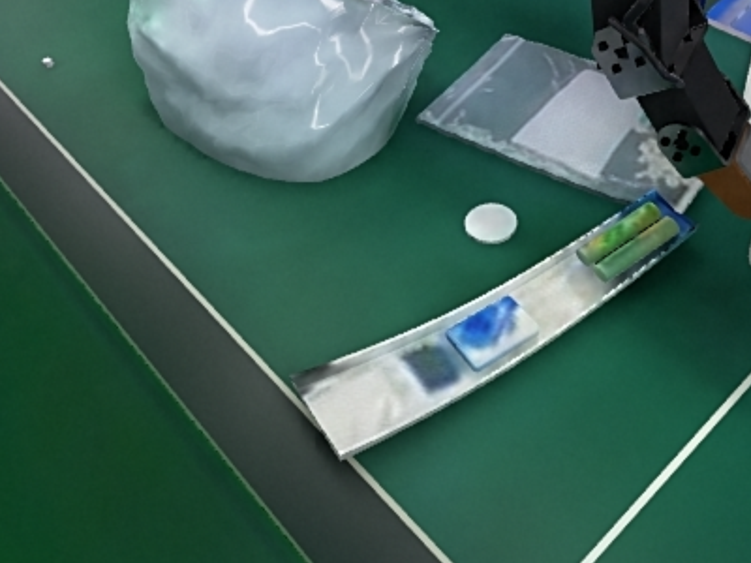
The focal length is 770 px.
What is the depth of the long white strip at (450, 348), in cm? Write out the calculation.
True size: about 19.4 cm
Edges: (313, 419), (697, 223)
Size in the image = sqrt((697 - 313)^2 + (419 - 223)^2) = 431 px
Distance = focal length * true size / size in the image = 770 * 19.4 / 431 = 34.7 cm
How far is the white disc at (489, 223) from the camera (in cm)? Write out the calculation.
True size: about 2.5 cm
Edges: (466, 223), (515, 223)
Size in the image = 515 - 466 = 49 px
Distance = focal length * true size / size in the image = 770 * 2.5 / 49 = 39.3 cm
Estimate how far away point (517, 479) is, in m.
0.292
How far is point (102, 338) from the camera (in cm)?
34.8
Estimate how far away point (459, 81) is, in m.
0.461
